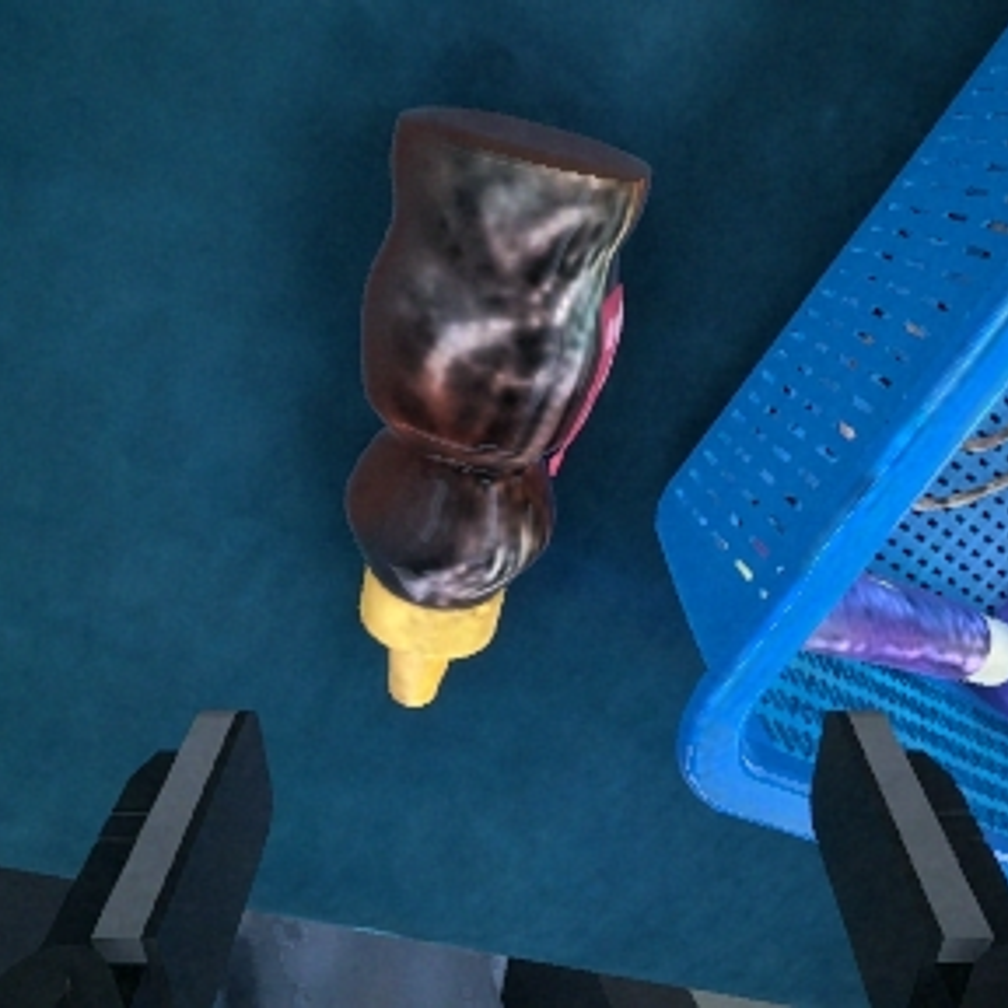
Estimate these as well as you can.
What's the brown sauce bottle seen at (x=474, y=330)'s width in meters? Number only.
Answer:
0.055
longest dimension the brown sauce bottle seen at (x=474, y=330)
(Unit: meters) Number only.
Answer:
0.114
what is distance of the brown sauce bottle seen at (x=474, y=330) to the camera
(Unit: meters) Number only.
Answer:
0.200
